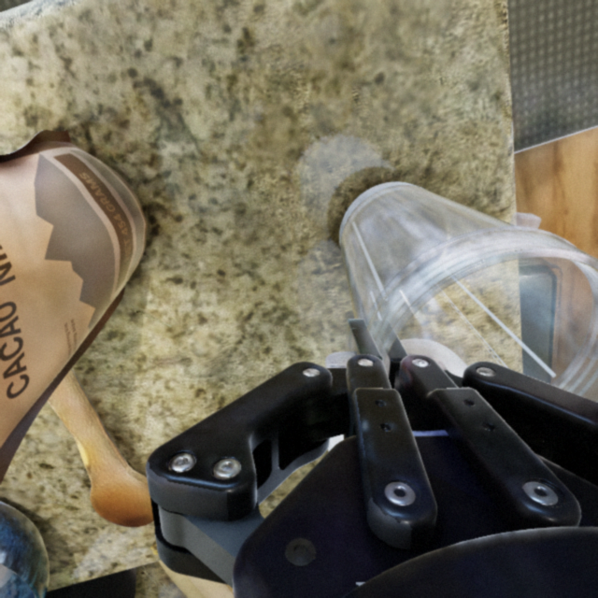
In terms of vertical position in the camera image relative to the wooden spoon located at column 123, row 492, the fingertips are further up.
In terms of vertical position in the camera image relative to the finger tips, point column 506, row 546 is further down.
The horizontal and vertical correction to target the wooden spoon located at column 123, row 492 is 0.196 m left and 0.234 m down.
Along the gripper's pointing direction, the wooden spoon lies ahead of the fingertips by 0.154 m.
